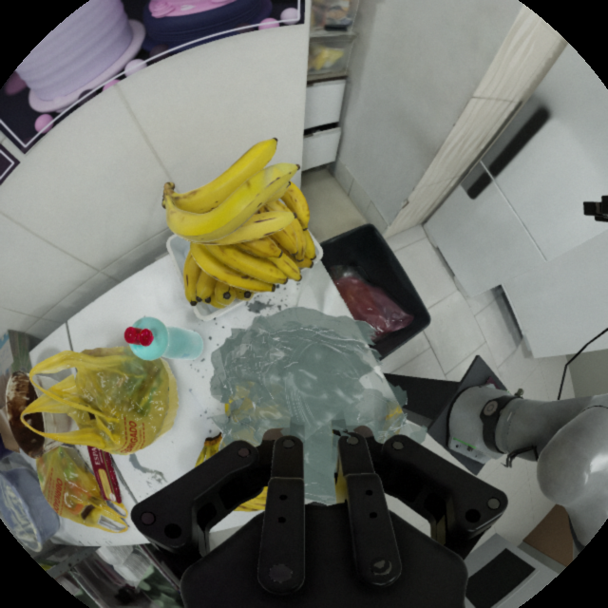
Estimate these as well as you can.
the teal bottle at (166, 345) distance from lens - 33.4 centimetres
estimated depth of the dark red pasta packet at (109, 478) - 40.4 centimetres
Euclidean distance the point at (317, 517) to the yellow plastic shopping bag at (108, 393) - 47.3 centimetres
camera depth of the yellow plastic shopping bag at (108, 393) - 35.2 centimetres
